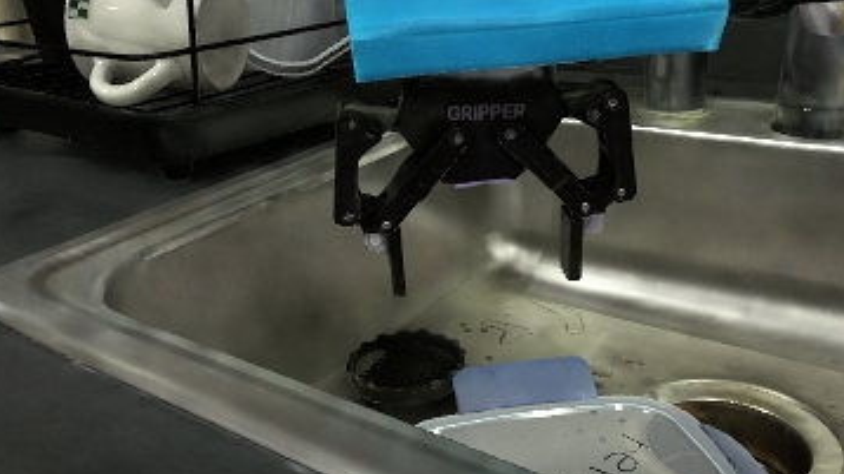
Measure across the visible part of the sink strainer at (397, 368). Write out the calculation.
Actual span ≈ 7.5 cm
Endpoints: (349, 373), (464, 362)
Apparent span = √((464 − 349)² + (373 − 362)²) = 116 px
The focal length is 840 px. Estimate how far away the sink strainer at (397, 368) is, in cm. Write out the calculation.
Depth = focal length × actual span / apparent span = 840 × 7.5 / 116 = 54.3 cm
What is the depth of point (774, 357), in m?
0.524
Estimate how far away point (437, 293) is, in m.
0.616
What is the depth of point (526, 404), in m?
0.465
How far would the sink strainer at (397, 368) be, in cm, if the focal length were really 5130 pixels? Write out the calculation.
Depth = focal length × actual span / apparent span = 5130 × 7.5 / 116 = 331.7 cm
